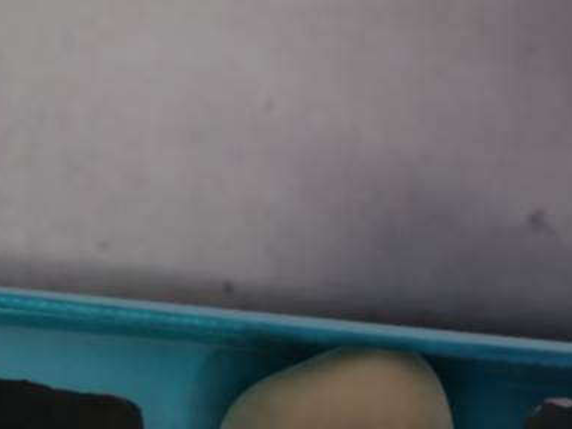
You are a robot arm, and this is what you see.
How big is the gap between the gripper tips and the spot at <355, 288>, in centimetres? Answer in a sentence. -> The distance separating the spot at <355, 288> from the fingertips is 3.1 centimetres.
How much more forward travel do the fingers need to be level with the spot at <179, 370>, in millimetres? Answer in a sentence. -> The approach depth from the fingertips to the spot at <179, 370> is about 22 millimetres.
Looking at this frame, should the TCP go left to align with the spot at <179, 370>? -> yes
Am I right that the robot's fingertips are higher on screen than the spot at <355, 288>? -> No.
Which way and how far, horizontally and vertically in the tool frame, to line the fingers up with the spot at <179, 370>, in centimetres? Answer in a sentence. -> To center the spot at <179, 370> on the tool axis, the gripper moves 2.4 centimetres to the left and 1.3 centimetres down.
